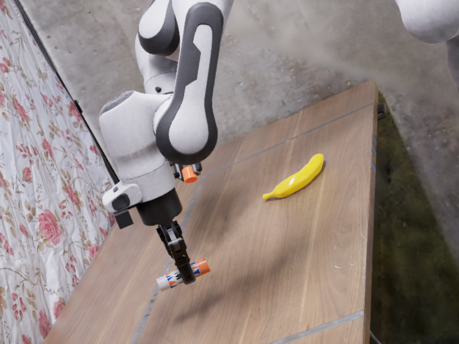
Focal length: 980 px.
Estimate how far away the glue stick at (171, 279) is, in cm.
168.6
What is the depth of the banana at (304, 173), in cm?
224.9
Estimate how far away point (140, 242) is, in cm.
234.0
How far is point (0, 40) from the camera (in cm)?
246.2
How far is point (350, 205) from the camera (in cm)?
191.0
